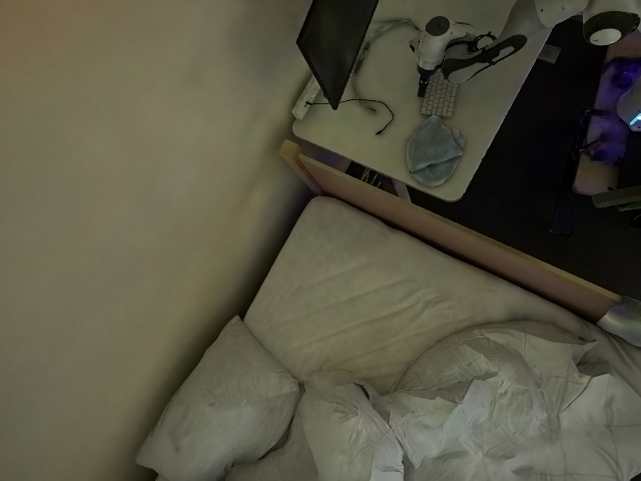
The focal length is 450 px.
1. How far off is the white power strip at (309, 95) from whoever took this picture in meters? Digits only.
1.78
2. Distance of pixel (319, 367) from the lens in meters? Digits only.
1.87
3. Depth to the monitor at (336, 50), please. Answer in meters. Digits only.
1.45
